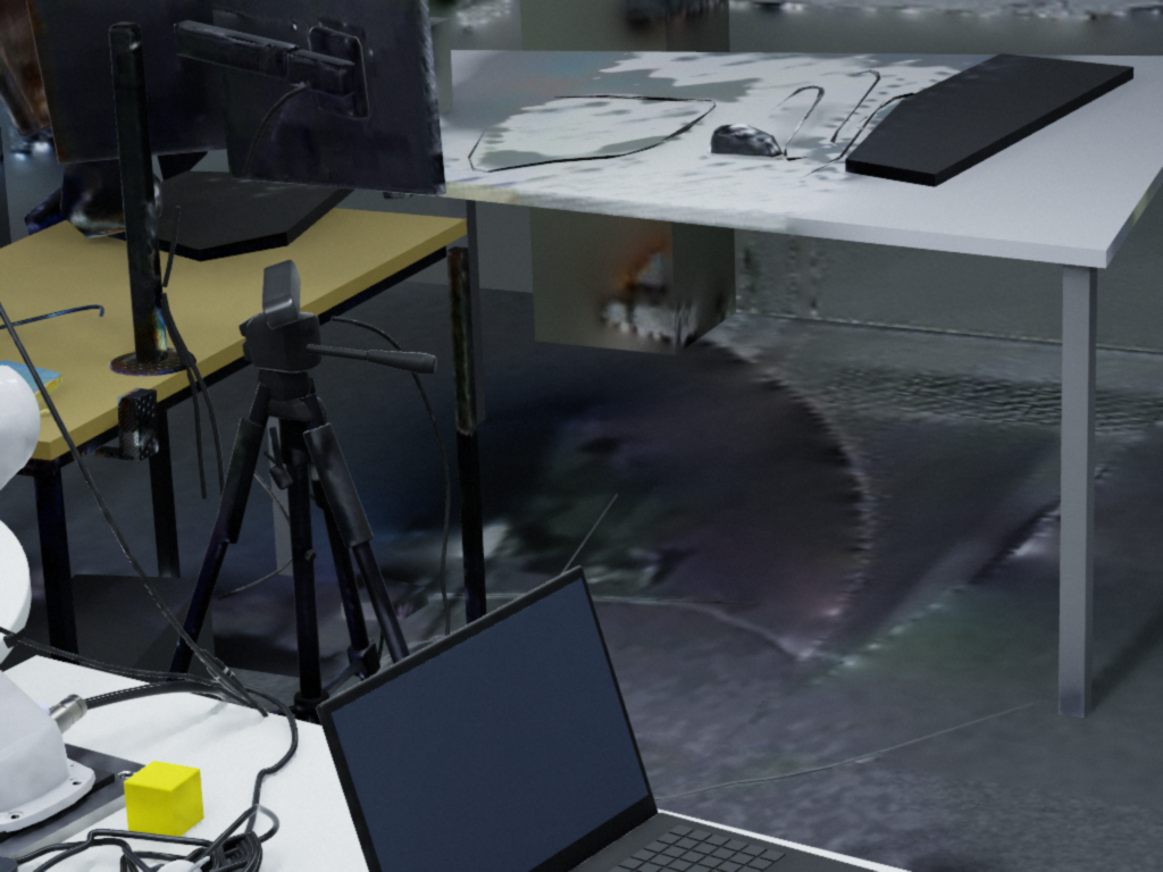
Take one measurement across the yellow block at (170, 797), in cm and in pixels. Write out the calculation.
True span ≈ 6.9 cm
Opposite edges: (126, 802), (201, 795)
Span in the image = √((201 − 126)² + (802 − 795)²) = 75 px
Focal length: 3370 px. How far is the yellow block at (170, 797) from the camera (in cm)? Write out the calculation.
Depth = focal length × true span / span in the image = 3370 × 6.9 / 75 = 310.0 cm
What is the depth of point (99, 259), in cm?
491.2
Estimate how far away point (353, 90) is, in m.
4.25
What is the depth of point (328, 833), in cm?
301.6
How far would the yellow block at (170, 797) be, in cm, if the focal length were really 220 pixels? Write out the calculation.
Depth = focal length × true span / span in the image = 220 × 6.9 / 75 = 20.2 cm
